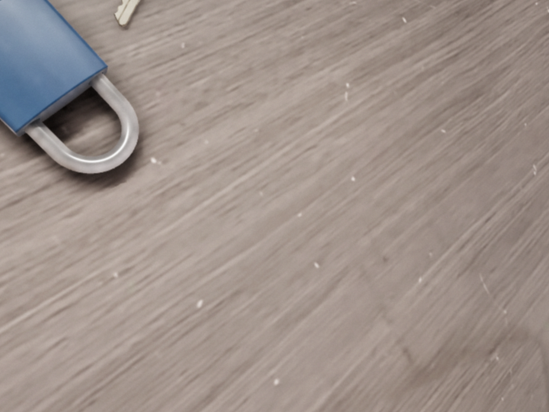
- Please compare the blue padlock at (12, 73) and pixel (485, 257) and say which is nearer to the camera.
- the blue padlock at (12, 73)
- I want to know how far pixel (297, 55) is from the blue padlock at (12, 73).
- 11.4 cm
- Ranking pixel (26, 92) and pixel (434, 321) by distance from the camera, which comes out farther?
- pixel (434, 321)
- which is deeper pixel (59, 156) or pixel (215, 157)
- pixel (215, 157)
